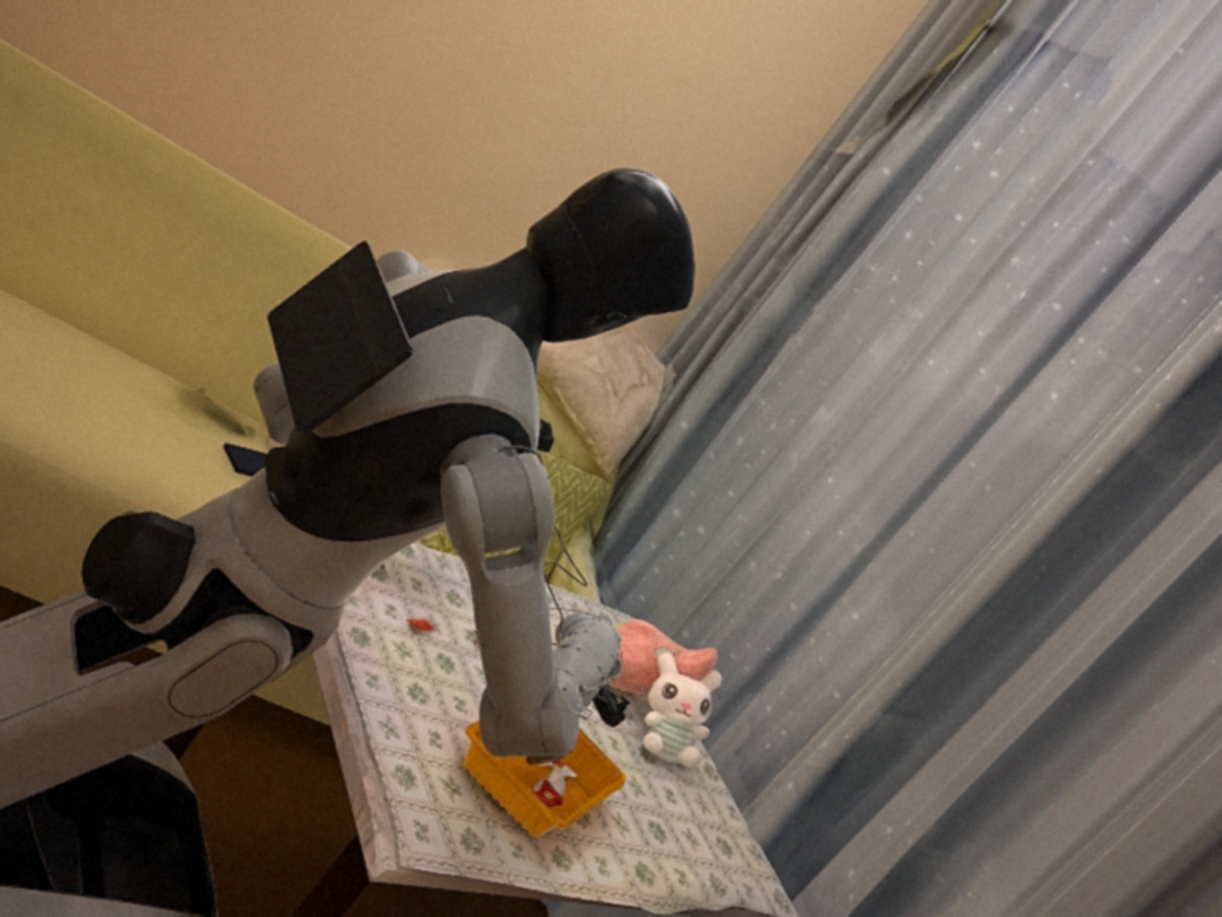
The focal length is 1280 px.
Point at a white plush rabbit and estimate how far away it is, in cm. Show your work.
Pixel: (680, 726)
Endpoints: (667, 762), (687, 676)
Apparent size = sqrt((687 - 667)^2 + (762 - 676)^2) = 88 px
Real size ≈ 16.2 cm
Depth = focal length * real size / apparent size = 1280 * 16.2 / 88 = 235.6 cm
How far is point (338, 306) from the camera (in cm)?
165.3
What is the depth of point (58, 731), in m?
1.710
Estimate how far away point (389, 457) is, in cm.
162.0
